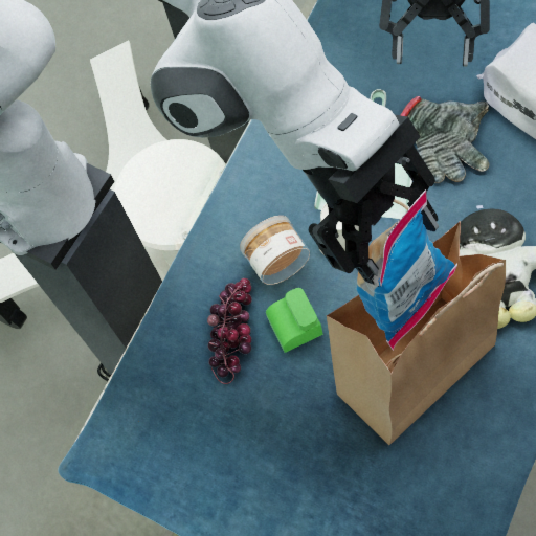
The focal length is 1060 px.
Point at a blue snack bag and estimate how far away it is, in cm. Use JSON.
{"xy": [402, 274], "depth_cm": 109.1}
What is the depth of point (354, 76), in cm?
169.7
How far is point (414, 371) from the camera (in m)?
1.301
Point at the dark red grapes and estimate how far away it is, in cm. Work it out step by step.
Pixel: (232, 327)
Edge pixels: (211, 331), (250, 331)
Apparent size = 250 - 211 = 39 px
True size ~ 5.7 cm
Distance from the camera = focal length * true size / apparent size = 1060 * 5.7 / 39 = 154.9 cm
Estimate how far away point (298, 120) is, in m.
0.971
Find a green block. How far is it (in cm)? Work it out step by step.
Pixel: (293, 324)
Edge pixels: (282, 298), (305, 343)
Apparent size = sqrt((305 - 282)**2 + (343 - 298)**2) = 51 px
True size ~ 7.1 cm
Distance from the camera = focal length * true size / apparent size = 1060 * 7.1 / 51 = 147.6 cm
